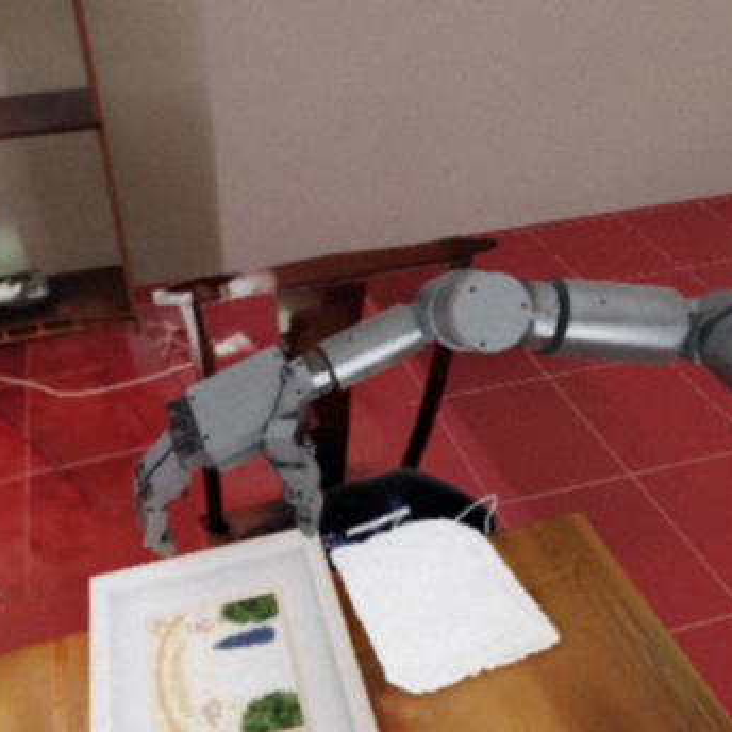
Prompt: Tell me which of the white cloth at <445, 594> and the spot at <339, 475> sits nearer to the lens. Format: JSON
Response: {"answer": "white cloth at <445, 594>"}

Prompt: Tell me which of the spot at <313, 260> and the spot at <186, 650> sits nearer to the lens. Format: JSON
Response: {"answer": "spot at <186, 650>"}

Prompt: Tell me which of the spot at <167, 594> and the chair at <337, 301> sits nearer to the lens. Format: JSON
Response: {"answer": "spot at <167, 594>"}

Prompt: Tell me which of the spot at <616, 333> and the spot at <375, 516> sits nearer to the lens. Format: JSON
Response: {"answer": "spot at <616, 333>"}

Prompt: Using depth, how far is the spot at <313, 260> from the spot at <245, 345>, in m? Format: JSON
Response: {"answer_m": 1.317}

